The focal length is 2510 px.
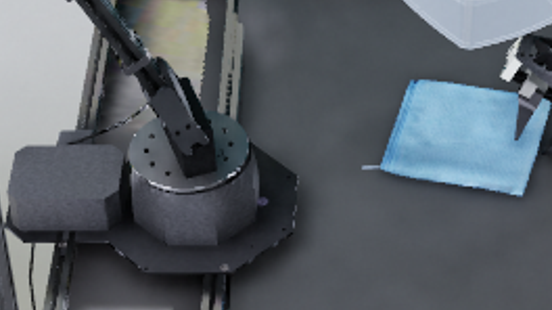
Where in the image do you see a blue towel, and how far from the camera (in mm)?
(475, 137), 2678 mm

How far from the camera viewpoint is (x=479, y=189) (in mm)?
2629

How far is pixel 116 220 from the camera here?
8.480 feet

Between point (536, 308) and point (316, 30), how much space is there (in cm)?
49.6

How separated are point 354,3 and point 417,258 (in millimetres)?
420

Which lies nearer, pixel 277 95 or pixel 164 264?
pixel 164 264

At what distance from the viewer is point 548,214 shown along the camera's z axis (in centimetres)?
259.6

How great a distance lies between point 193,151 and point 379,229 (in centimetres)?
22.6

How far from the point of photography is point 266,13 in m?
2.825

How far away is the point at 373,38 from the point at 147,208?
402 millimetres

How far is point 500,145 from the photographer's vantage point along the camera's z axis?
2.666 m

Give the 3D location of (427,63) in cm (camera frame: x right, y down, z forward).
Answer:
(16.8, -10.1, 278.3)

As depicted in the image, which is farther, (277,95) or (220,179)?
(277,95)

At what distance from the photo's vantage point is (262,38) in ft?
9.225

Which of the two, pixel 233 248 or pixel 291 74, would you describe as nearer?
pixel 233 248

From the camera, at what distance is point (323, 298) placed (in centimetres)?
252.4

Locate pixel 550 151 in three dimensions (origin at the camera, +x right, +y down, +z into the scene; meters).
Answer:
(0.292, -0.003, 2.655)

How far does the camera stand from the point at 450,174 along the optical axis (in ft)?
8.647
